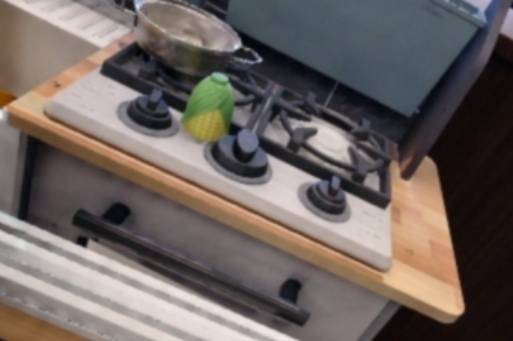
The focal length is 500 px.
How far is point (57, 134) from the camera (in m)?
0.361
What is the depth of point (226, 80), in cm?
39.0
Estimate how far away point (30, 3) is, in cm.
48.9
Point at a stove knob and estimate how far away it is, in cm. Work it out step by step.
Position in the image: (325, 200)
Edge pixels: (321, 180), (333, 214)
Size in pixels = √((333 - 321)² + (214 - 180)²) = 36 px
Actual size ≈ 3.1 cm
Depth = focal length × actual size / size in pixels = 500 × 3.1 / 36 = 43.1 cm
